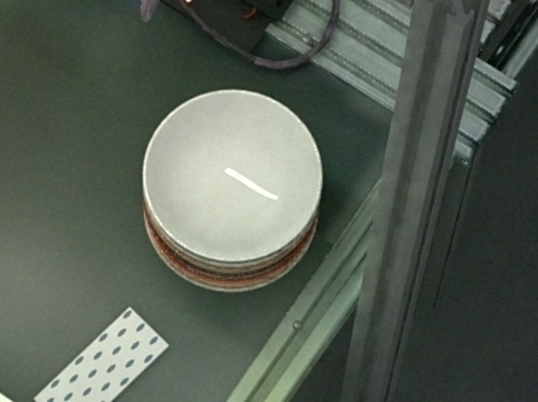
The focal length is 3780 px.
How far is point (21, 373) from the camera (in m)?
3.50
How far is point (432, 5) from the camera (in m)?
2.52
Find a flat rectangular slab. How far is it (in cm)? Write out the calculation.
Location: (112, 358)
Edge pixels: (82, 352), (120, 392)
Span in pixels = sqrt((120 - 82)^2 + (392 - 352)^2) = 55 px
Actual span: about 5.2 cm
Distance = focal length * actual span / span in pixels = 3780 * 5.2 / 55 = 357.4 cm
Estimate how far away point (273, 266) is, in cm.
339.9
